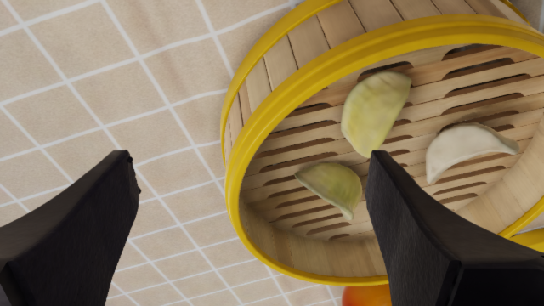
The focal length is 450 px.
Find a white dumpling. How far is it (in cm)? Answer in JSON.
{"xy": [474, 139], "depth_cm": 27.4}
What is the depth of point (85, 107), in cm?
28.4
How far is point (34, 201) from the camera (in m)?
0.34
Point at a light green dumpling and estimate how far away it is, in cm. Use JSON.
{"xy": [375, 109], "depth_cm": 25.0}
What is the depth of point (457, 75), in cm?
26.7
